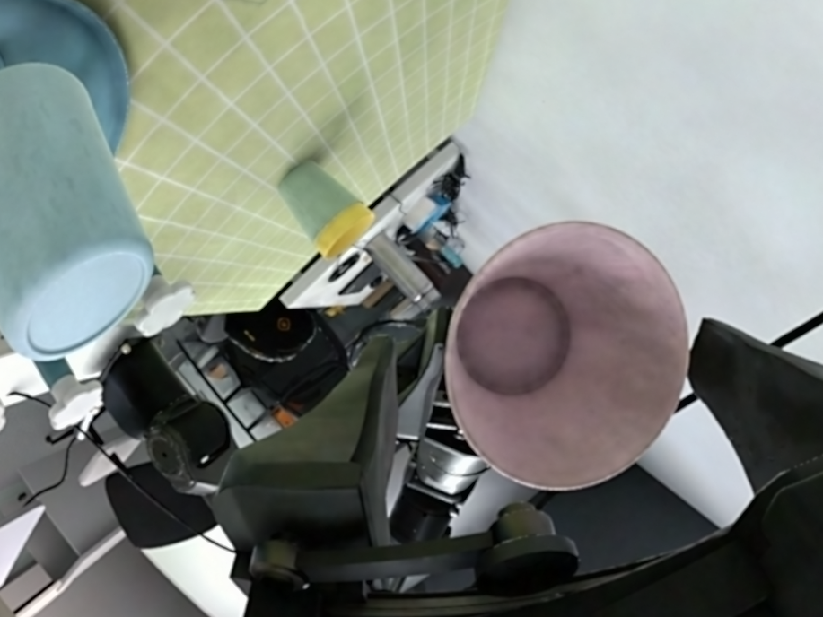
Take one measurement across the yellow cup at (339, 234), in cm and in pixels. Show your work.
Actual span ≈ 7.1 cm
Edge pixels: (321, 253), (366, 207)
Apparent span = sqrt((366 - 321)^2 + (253 - 207)^2) = 64 px
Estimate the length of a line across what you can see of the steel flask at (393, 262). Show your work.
Actual span ≈ 24.9 cm
Edge pixels: (371, 238), (432, 304)
Apparent span = sqrt((432 - 371)^2 + (304 - 238)^2) = 90 px
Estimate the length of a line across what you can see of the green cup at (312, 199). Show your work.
Actual span ≈ 6.5 cm
Edge pixels: (293, 217), (336, 179)
Apparent span = sqrt((336 - 293)^2 + (217 - 179)^2) = 57 px
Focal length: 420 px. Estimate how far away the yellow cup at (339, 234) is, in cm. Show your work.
Depth = focal length * actual span / apparent span = 420 * 7.1 / 64 = 46.6 cm
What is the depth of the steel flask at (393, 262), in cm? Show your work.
Depth = focal length * actual span / apparent span = 420 * 24.9 / 90 = 116.2 cm
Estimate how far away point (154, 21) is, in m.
0.155
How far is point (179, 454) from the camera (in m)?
0.358
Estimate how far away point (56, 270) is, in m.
0.077
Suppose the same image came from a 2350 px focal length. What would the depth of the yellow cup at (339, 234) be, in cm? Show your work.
Depth = focal length * actual span / apparent span = 2350 * 7.1 / 64 = 260.7 cm
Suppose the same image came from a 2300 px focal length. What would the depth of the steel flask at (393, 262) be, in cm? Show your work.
Depth = focal length * actual span / apparent span = 2300 * 24.9 / 90 = 636.3 cm
